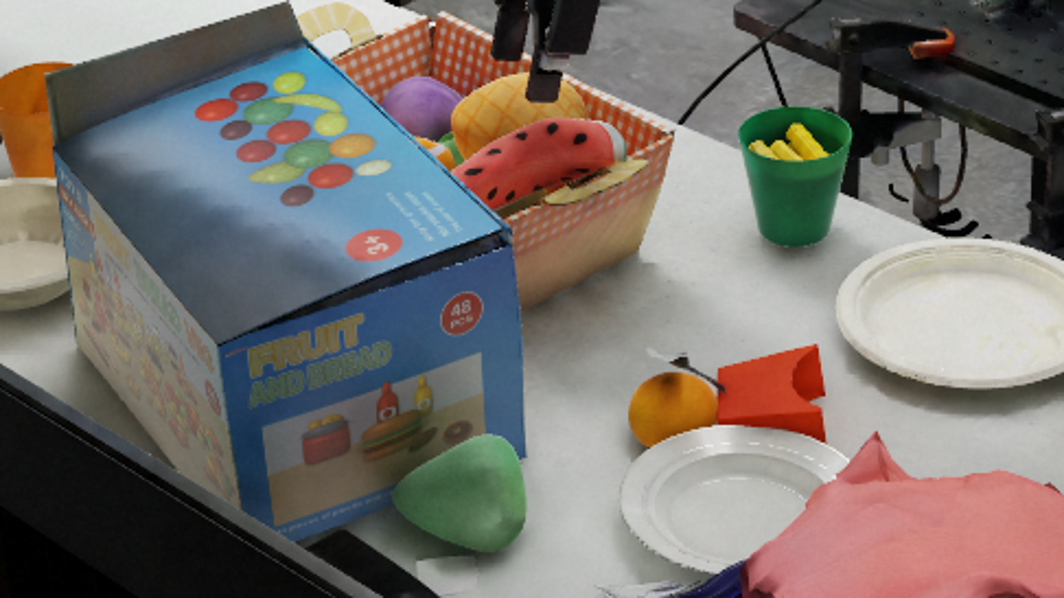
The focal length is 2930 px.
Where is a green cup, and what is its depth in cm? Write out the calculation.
Location: (806, 217)
Edge pixels: (794, 107), (794, 247)
Size in the image = 247 − 107 = 140 px
True size ≈ 10.2 cm
Depth = focal length × true size / size in the image = 2930 × 10.2 / 140 = 213.5 cm
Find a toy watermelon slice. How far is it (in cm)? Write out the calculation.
Location: (491, 167)
Edge pixels: (525, 125), (550, 187)
Size in the image = √((550 − 525)² + (187 − 125)²) = 67 px
True size ≈ 4.7 cm
Depth = focal length × true size / size in the image = 2930 × 4.7 / 67 = 205.5 cm
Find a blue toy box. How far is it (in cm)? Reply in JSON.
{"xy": [327, 369], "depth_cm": 178.4}
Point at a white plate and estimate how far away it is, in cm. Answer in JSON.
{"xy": [905, 294], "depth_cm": 202.4}
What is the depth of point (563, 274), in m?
2.051
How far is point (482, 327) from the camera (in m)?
1.829
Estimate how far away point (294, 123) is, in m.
1.937
